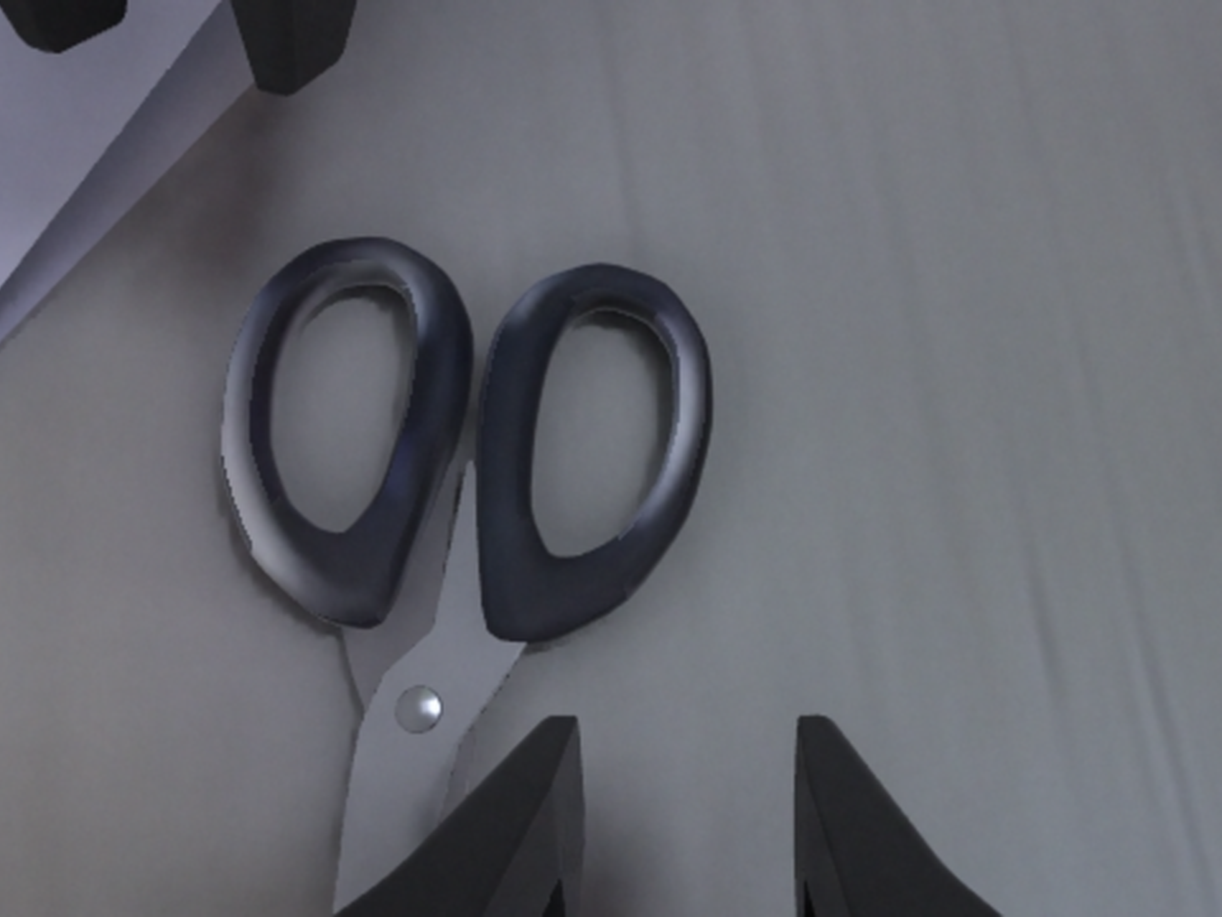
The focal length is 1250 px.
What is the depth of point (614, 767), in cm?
16.1
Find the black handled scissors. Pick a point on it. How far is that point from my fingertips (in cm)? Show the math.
Where the fingertips would meet: at (688, 767), depth ≈ 11.8 cm
Black handled scissors: at (428, 610), depth ≈ 15.9 cm
Forward = object depth − fingertip depth = 15.9 − 11.8 = 4.1 cm
Right of the fingertips ≈ -3.7 cm
Down from the fingertips ≈ -1.0 cm
Total distance = √(forward² + right² + down²) = √(4.1² + (-3.7)² + (-1.0)²) = 5.6 cm
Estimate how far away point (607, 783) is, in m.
0.160
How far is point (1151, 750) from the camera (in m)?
0.164
